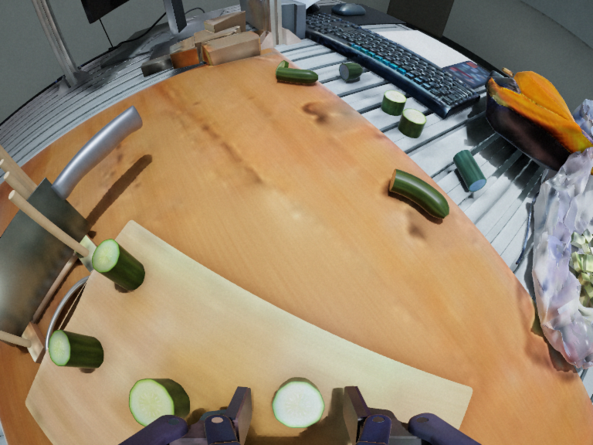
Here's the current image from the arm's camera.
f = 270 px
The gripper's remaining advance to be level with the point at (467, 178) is 10.0 centimetres.
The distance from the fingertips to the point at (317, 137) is 25.9 centimetres.
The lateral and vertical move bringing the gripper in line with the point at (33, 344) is 26.0 centimetres to the left and 1.3 centimetres down.
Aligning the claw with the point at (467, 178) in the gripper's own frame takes 19.2 centimetres to the right and 16.9 centimetres up.
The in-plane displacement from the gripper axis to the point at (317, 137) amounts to 2.4 centimetres to the right and 22.1 centimetres up.
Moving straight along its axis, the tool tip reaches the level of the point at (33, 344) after 2.1 centimetres.
